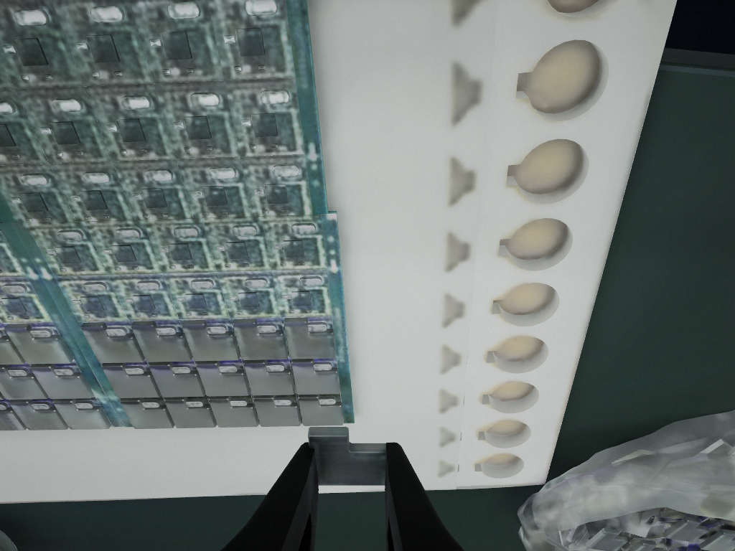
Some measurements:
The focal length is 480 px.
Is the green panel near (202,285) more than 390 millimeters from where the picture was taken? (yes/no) No
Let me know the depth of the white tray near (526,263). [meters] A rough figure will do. 0.18 meters
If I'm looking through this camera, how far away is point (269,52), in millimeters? 126 millimeters
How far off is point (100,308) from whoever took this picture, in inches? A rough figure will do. 7 inches
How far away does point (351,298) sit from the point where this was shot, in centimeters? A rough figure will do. 18 centimeters
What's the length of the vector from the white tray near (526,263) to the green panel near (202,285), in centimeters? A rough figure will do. 12 centimeters
